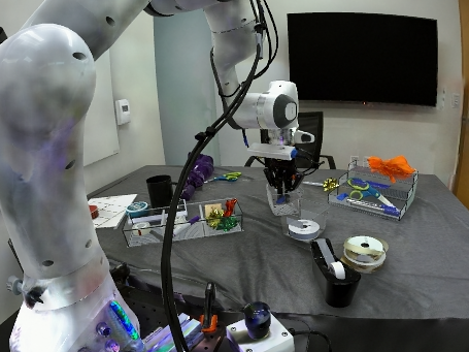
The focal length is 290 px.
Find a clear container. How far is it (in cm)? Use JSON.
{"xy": [297, 224], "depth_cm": 69.1}
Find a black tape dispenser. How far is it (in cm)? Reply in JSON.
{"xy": [345, 291], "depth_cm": 45.5}
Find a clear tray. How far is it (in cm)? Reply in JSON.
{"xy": [353, 170], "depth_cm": 100.4}
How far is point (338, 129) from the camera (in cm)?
236.6
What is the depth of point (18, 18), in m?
0.625
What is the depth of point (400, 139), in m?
2.253
